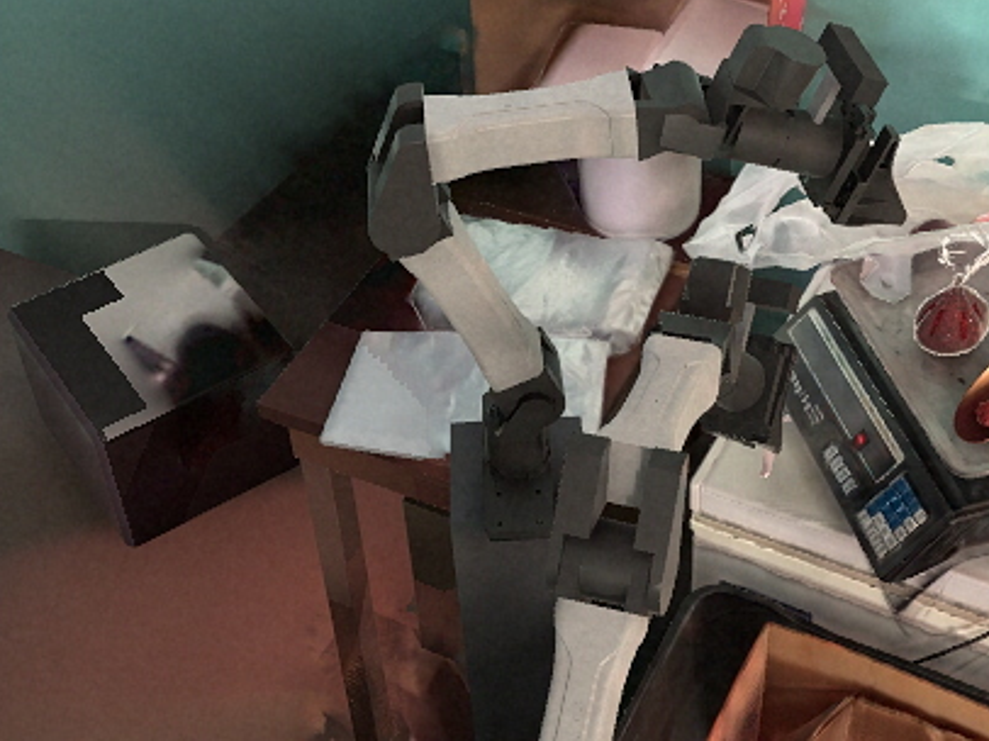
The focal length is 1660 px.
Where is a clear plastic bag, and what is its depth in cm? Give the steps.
Position in the image: (941, 325)
Endpoints: (941, 355), (982, 229)
Apparent size = sqrt((982 - 941)^2 + (355 - 229)^2) = 133 px
Real size ≈ 13.0 cm
Depth = focal length * real size / apparent size = 1660 * 13.0 / 133 = 162.3 cm
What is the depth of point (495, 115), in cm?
141.5
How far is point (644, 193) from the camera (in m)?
2.220
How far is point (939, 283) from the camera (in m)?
1.734
